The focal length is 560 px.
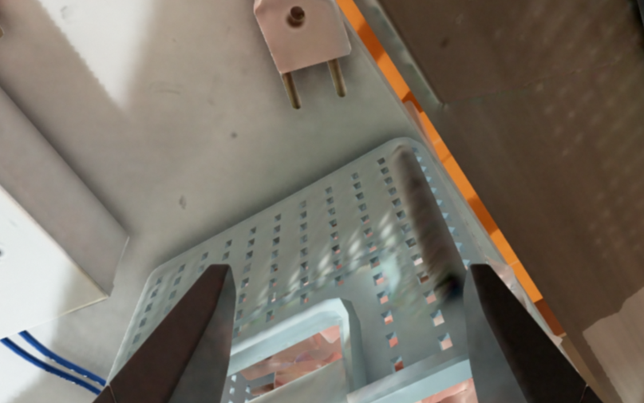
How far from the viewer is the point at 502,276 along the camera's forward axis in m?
0.264

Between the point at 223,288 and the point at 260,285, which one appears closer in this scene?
the point at 223,288

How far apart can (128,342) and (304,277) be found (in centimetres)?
9.0

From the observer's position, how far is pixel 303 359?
29.8cm

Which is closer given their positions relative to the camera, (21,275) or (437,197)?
(437,197)

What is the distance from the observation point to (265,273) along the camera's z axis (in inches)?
8.86

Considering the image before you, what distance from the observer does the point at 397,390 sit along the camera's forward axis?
0.450 feet

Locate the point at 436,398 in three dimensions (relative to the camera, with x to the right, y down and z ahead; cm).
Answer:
(6.0, 10.3, 28.9)

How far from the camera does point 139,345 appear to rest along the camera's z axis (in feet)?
0.775

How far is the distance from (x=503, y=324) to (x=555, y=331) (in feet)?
4.280

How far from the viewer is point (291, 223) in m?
0.245

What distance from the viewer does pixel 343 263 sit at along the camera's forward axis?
0.656 feet

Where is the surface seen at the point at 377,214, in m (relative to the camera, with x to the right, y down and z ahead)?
(0.021, 0.005, 0.212)

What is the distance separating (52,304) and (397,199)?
152 millimetres

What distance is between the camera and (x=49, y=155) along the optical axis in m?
0.244

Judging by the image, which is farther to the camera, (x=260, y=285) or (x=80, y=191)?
(x=80, y=191)

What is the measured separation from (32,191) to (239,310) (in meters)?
0.093
